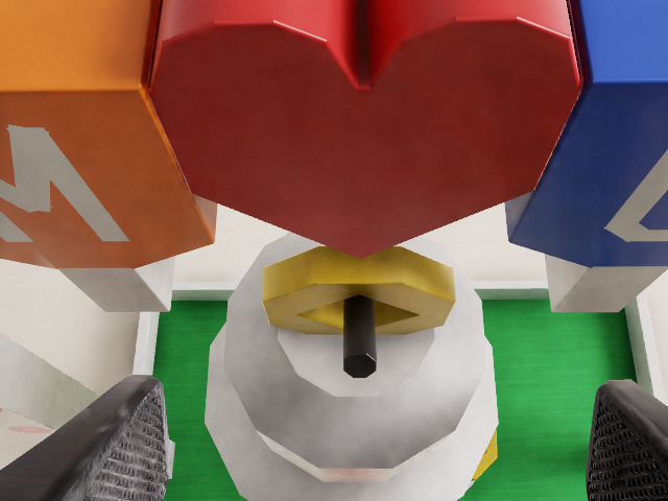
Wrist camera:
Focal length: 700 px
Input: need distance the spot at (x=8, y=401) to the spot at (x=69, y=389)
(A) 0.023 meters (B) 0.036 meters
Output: B
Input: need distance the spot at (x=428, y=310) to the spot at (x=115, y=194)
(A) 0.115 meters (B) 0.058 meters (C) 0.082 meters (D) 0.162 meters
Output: B
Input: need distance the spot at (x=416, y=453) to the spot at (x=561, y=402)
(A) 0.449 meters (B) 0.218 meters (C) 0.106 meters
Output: B
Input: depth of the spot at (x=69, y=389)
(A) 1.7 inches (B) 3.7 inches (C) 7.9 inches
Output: C
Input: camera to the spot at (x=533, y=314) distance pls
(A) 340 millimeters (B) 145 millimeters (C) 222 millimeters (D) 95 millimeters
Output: A
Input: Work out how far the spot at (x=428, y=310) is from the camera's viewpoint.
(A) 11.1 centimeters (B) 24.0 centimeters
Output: A
